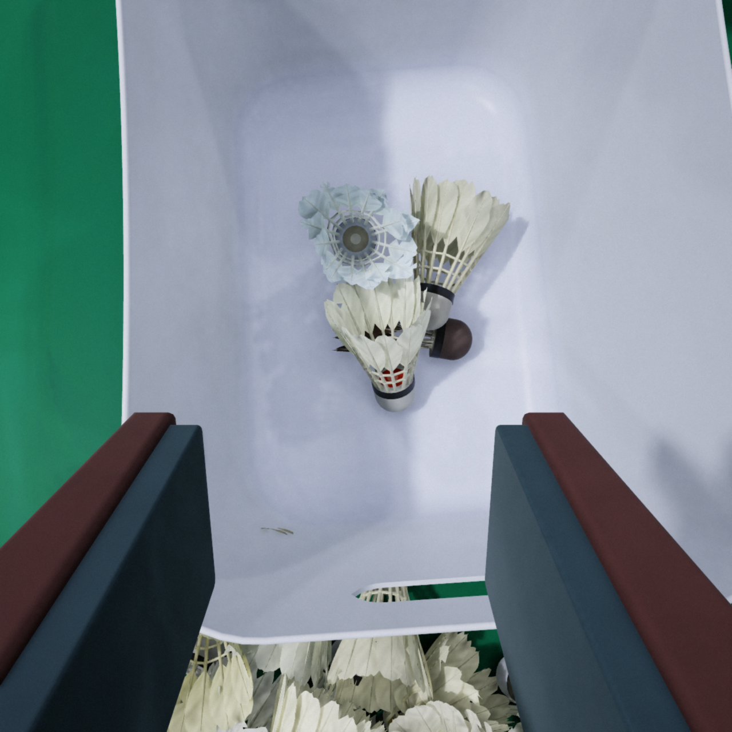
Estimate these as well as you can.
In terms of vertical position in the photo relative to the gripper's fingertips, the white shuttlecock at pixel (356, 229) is further up.
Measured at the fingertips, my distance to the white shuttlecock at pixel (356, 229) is 37.0cm.
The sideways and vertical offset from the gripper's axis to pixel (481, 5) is 6.9cm right and 10.4cm up.
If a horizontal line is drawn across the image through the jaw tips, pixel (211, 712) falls below it.
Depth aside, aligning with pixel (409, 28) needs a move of 2.8cm right and 9.3cm up.
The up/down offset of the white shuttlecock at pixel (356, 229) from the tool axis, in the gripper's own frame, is 2.4cm down.
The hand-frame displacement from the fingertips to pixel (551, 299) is 11.5cm right, 6.4cm down and 34.6cm forward.
